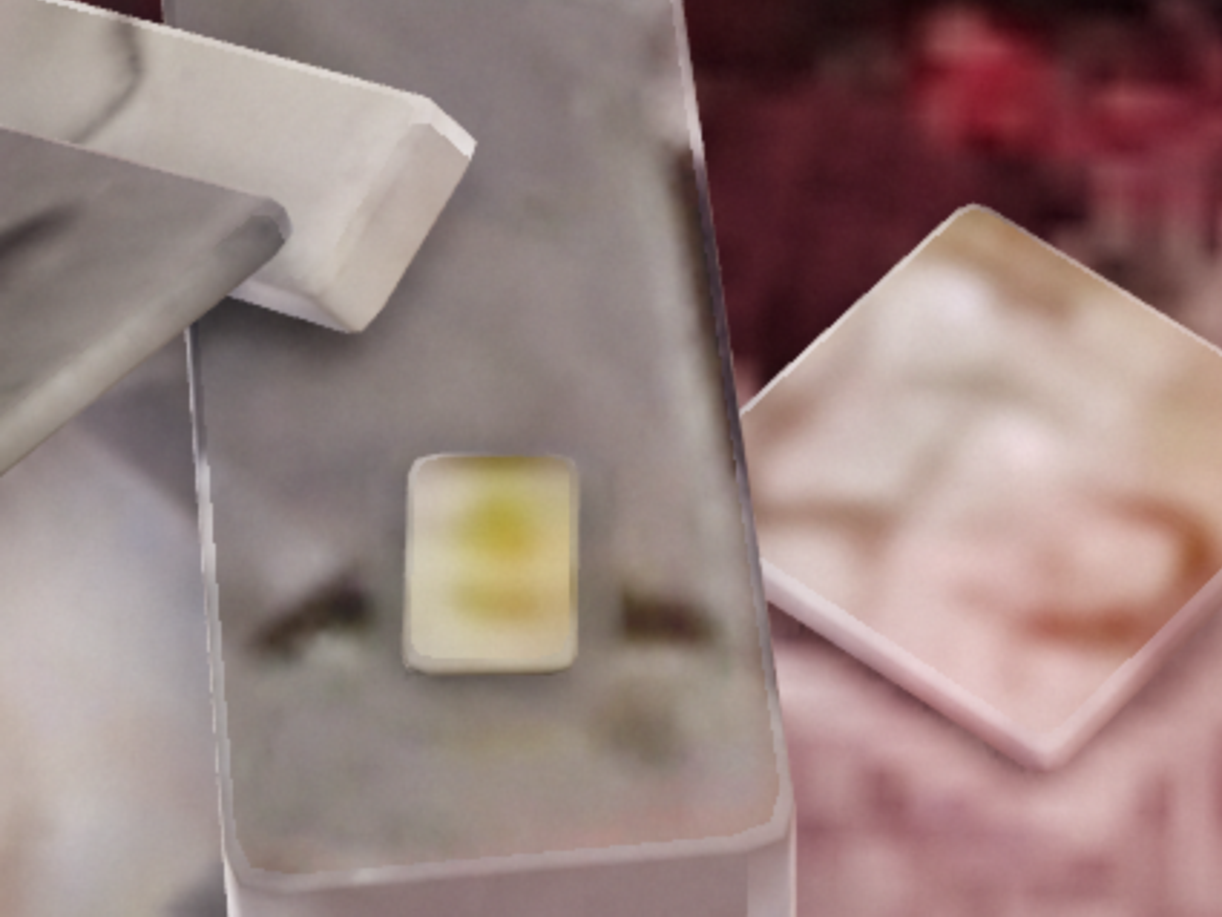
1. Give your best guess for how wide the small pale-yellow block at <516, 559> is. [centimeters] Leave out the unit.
2.6
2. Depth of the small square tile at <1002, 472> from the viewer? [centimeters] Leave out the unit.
119.6
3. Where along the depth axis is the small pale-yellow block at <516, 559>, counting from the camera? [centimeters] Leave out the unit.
108.5
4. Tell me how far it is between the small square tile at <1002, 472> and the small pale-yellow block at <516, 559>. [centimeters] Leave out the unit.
13.2
